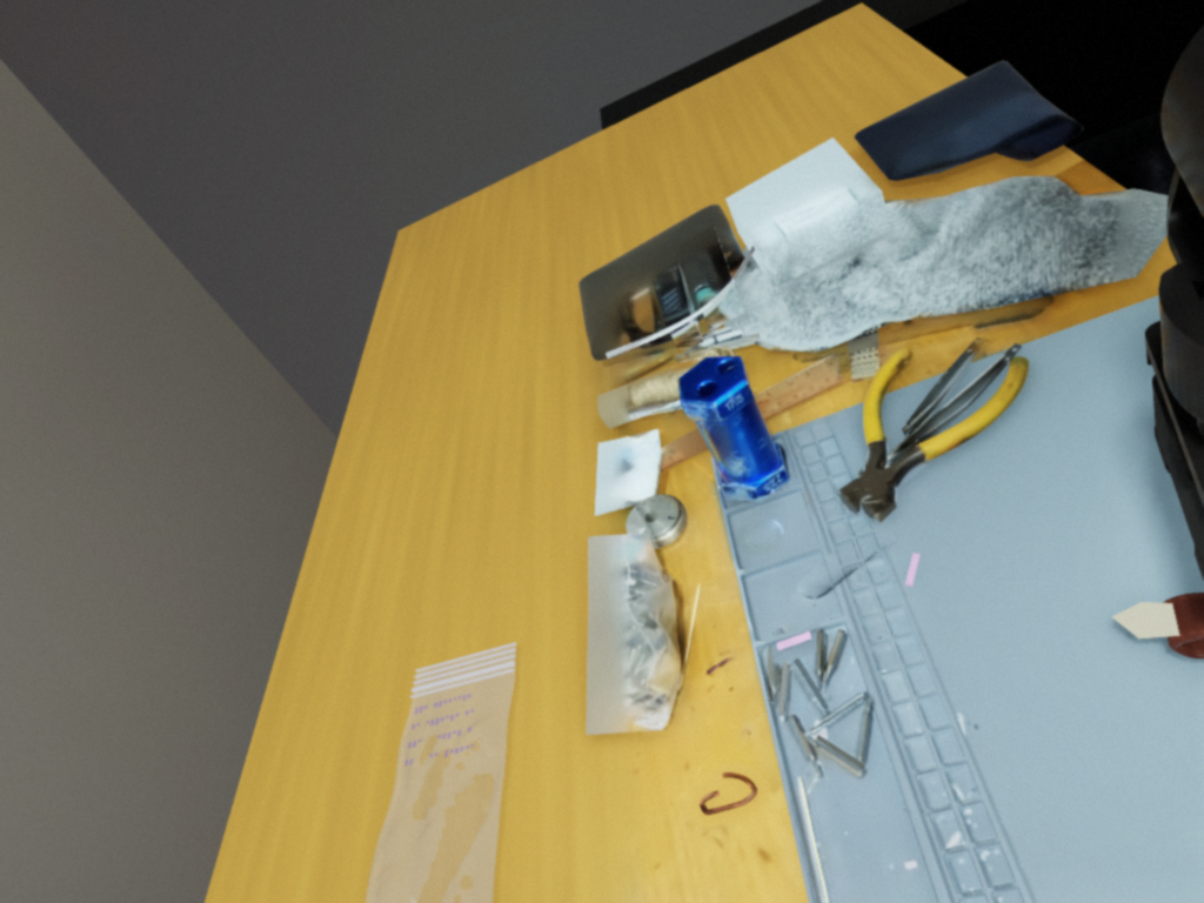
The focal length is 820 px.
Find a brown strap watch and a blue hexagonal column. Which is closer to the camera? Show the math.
Brown strap watch: pixel (1146, 620), depth ~ 28.9 cm
Blue hexagonal column: pixel (707, 405), depth ~ 41.2 cm
Depths: 28.9 < 41.2
Closer: brown strap watch
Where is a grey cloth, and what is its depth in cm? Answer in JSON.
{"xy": [948, 263], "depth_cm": 51.3}
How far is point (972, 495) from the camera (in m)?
0.398
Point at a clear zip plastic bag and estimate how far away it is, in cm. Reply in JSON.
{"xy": [459, 778], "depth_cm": 40.2}
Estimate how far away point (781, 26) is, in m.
1.859
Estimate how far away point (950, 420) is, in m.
0.437
